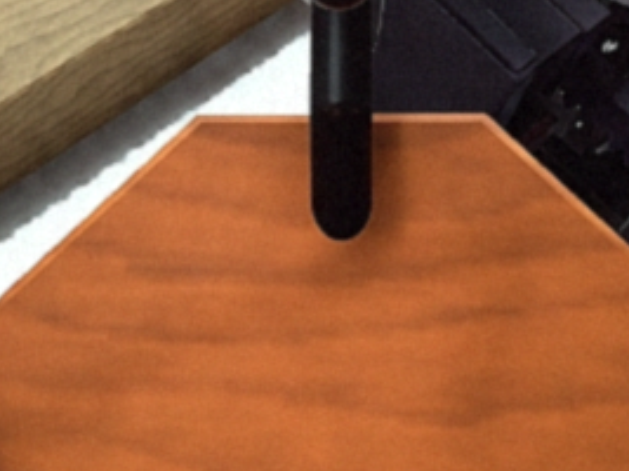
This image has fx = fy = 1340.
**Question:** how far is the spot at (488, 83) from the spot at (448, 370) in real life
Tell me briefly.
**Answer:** Going straight from the spot at (448, 370) to the spot at (488, 83) covers 8.8 cm.

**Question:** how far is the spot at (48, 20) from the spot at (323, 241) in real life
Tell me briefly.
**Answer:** Going straight from the spot at (323, 241) to the spot at (48, 20) covers 30.3 cm.

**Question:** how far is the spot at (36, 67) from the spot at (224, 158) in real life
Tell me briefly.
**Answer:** Going straight from the spot at (224, 158) to the spot at (36, 67) covers 28.2 cm.

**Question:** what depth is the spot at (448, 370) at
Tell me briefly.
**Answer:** From the lens, the spot at (448, 370) is about 9.4 cm away.

